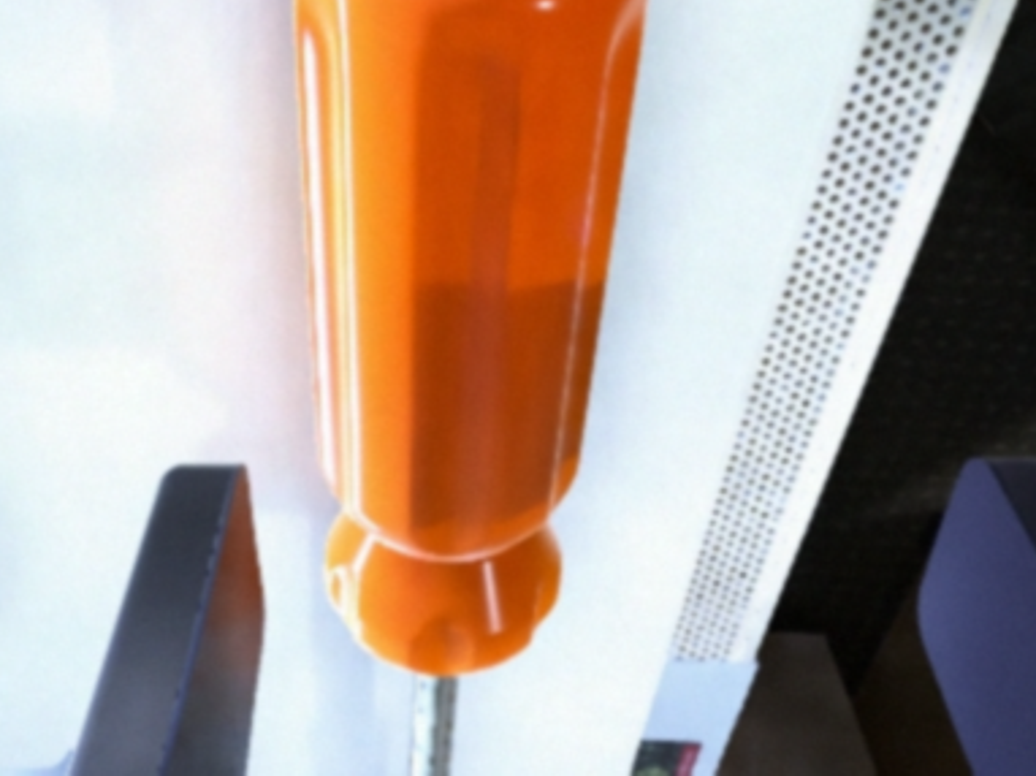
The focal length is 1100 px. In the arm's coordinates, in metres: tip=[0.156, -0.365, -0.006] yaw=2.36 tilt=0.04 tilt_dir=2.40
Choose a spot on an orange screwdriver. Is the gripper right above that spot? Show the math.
Orange screwdriver: pixel (443, 544)
Going straight down, the gripper lands at: (571, 397)
Error right in the image ≈ -0.013 m
Error up in the image ≈ -0.013 m
Image right, in the arm's axes = (cos(yaw), sin(yaw)) = (cos(2.36), sin(2.36)) = (-0.710, 0.704)
Image up, in the arm's axes = (-sin(yaw), cos(yaw)) = (-0.704, -0.710)
Move = error right × image right + error up × image up = -0.013 × (-0.710, 0.704) + (-0.013) × (-0.704, -0.710) = (0.018, 0.000) m
New position = tip + move = (0.156, -0.365) + (0.018, 0.000) = (0.174, -0.365) m
Length of the move = √(0.018² + 0.000²) = 0.018 m
Lined up (within 0.02 m)? 0.018 < 0.02, so yes
